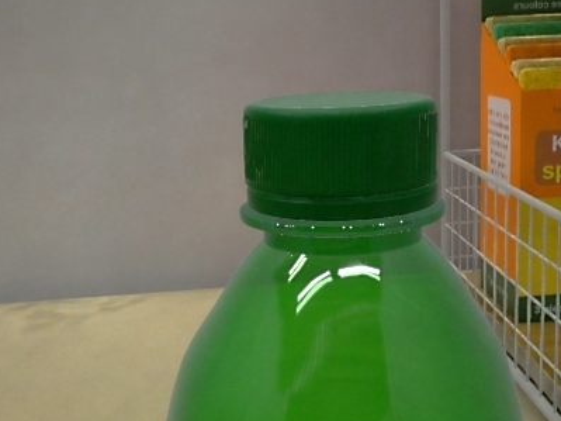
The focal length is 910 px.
Taking 40 inches as the threshold, is the white wire shelf at pixel (560, 352) beyond it from the camera? Write 1 for yes and 0 for no. Answer: 0
Distance of the spot at (125, 59) from the lens (inches)? Roughly is fine. Answer: 21 inches.
From this vantage point, how far off is the spot at (258, 89) (inches)? Roughly is fine. Answer: 21 inches.
